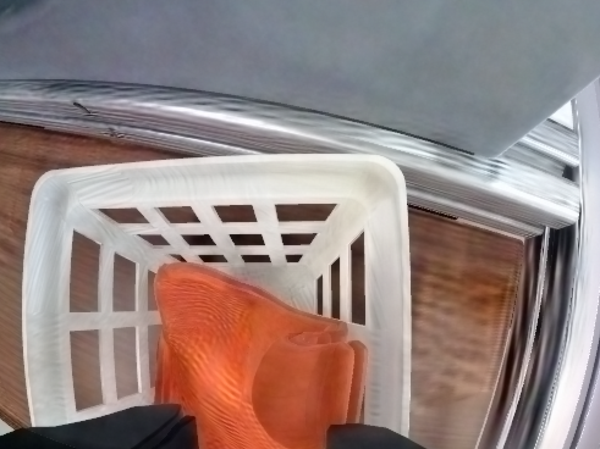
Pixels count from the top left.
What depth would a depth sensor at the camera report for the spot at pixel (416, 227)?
About 5.3 inches.
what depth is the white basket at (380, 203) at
About 3.2 inches.
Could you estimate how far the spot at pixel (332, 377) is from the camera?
About 2.4 inches.
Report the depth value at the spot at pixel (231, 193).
About 3.3 inches.
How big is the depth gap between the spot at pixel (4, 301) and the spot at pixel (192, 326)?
About 0.9 inches.
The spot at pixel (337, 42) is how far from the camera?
About 2.8 inches.
